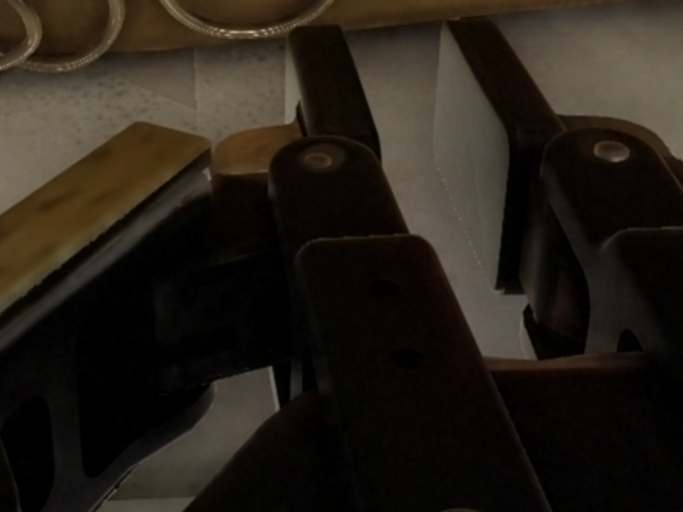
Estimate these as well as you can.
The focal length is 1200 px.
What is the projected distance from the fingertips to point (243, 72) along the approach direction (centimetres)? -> 3.4 centimetres.
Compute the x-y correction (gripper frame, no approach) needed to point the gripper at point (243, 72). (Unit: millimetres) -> 18 millimetres to the left and 14 millimetres down.
